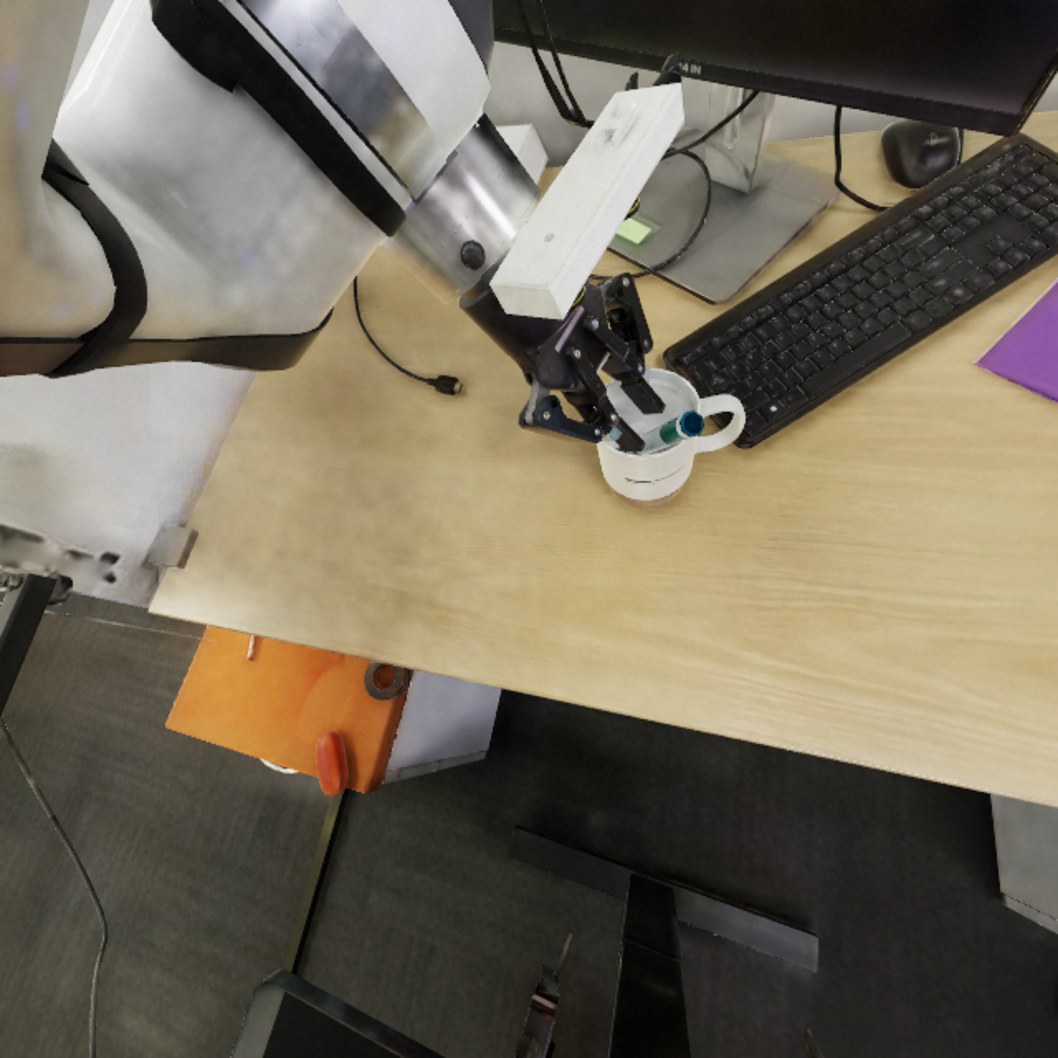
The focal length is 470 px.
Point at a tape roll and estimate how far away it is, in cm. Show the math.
Location: (379, 691)
Edge pixels: (363, 677), (407, 687)
Apparent span = sqrt((407 - 363)^2 + (687 - 677)^2) = 45 px
Physical span ≈ 6.9 cm
Depth = focal length * physical span / apparent span = 470 * 6.9 / 45 = 72.1 cm
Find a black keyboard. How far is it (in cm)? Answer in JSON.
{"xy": [981, 240], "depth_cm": 47.6}
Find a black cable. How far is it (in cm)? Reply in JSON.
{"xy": [696, 157], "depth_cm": 56.0}
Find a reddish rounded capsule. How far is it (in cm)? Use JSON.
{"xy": [329, 756], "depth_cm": 66.8}
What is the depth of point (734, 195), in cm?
59.0
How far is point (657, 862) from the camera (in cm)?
101.0
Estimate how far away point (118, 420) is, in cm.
56.5
